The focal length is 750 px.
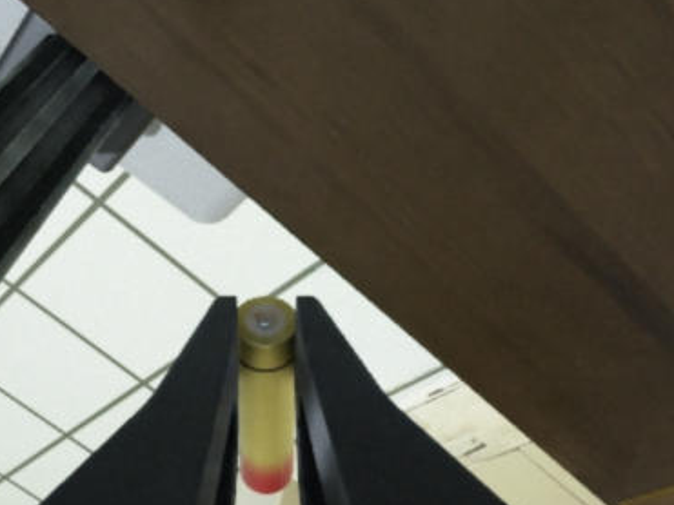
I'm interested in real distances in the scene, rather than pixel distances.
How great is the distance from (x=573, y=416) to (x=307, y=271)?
39.13 inches

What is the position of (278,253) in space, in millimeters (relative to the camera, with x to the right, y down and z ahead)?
(-93, 1, 1189)

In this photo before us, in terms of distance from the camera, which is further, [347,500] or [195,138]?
[195,138]

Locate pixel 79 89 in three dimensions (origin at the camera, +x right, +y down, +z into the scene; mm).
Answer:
(-231, -146, 643)

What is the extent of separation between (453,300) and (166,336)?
122.4 centimetres

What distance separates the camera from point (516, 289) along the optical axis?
191mm

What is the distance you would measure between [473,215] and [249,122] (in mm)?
56

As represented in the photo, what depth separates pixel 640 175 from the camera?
0.542 ft

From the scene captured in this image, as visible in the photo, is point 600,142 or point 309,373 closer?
point 309,373

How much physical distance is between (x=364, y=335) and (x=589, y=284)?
1.101 m

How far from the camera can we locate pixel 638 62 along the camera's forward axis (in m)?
0.149

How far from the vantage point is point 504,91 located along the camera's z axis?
15.7 centimetres

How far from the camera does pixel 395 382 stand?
4.408ft

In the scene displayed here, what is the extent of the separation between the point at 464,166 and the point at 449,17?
0.035 m

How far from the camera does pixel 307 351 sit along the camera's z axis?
9.3cm

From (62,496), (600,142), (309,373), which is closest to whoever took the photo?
(62,496)

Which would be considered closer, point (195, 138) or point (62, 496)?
point (62, 496)

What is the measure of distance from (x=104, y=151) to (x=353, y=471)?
743 mm

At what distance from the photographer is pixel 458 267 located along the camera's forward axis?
18.9 centimetres

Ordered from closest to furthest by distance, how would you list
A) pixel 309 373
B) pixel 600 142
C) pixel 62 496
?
pixel 62 496, pixel 309 373, pixel 600 142

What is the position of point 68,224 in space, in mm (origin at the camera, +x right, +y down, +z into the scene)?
(-451, -46, 1217)

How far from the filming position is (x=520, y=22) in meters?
0.147

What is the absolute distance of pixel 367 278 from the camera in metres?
0.196
